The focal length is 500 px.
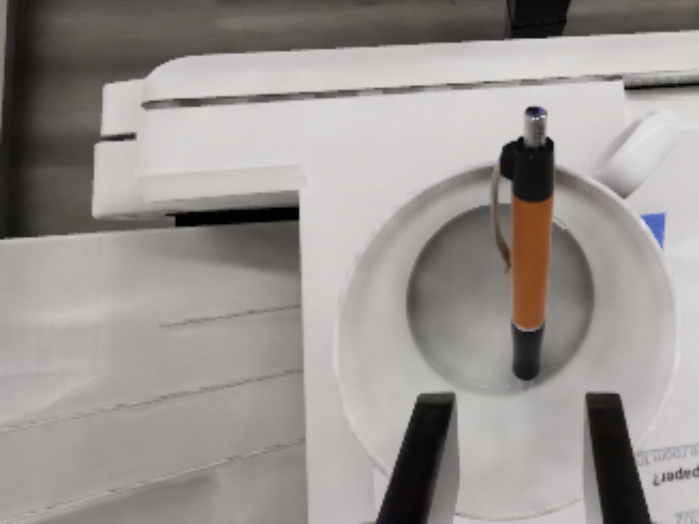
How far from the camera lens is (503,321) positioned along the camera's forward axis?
21.3cm

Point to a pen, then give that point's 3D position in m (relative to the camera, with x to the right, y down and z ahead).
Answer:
[531,180], at (0.046, -0.020, 0.115)

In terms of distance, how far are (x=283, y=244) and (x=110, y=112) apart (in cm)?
11.5

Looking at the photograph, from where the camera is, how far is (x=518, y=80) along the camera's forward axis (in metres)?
0.21

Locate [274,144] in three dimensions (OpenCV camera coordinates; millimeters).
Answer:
(-27, -56, 243)

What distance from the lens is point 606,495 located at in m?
0.07

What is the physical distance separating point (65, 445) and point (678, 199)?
0.32m

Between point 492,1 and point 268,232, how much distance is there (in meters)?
1.09

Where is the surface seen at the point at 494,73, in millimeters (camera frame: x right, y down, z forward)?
(68, -88, 214)

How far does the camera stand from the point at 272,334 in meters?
0.34

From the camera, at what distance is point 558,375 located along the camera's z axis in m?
0.20

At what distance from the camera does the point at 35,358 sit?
0.33m

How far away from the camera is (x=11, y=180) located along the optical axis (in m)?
1.46

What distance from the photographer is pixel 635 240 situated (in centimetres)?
12.3

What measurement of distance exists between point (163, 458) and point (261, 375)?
54 millimetres
